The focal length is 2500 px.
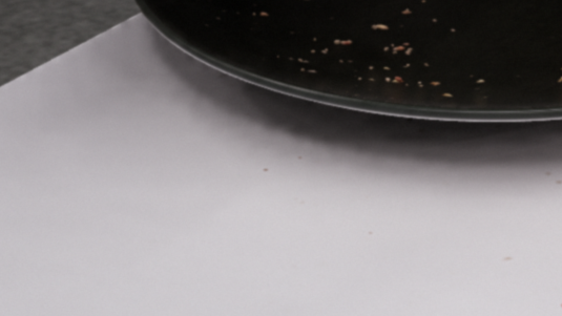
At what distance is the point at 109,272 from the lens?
63.1cm

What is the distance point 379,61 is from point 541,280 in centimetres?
11.4

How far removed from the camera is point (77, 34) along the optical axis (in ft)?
7.424

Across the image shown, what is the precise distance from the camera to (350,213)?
65.6cm

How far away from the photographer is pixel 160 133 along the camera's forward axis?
699 mm

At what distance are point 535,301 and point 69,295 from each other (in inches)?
4.53

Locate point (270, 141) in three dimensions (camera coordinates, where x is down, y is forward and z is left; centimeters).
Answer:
(-0.5, 69.4, 0.3)

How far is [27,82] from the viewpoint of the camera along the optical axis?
730mm

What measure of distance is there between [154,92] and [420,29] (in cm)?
8.1

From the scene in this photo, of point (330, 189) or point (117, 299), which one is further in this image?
point (330, 189)

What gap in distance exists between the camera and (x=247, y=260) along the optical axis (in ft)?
2.083

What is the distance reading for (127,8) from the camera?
7.581 ft

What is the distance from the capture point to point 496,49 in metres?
0.723

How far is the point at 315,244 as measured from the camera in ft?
2.106

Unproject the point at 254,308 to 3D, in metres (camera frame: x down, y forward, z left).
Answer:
(0.037, 0.614, 0.006)

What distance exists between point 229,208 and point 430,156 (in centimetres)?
6.1

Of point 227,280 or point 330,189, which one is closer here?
point 227,280

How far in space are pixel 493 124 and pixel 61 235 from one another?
0.430 feet

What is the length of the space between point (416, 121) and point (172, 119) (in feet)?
0.226

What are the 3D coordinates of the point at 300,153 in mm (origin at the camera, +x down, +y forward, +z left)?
(-1, 687, -5)
